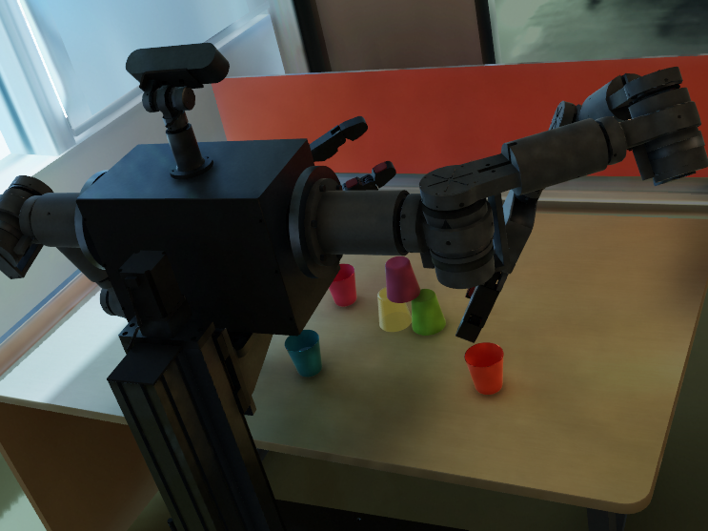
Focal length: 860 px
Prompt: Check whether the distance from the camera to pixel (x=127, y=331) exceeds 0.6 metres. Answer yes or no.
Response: yes

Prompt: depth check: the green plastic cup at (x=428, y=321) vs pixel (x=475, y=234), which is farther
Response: green plastic cup at (x=428, y=321)

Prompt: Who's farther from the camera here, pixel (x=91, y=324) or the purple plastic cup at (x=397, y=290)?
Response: pixel (x=91, y=324)

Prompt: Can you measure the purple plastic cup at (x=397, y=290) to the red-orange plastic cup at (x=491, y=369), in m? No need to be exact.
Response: 0.3

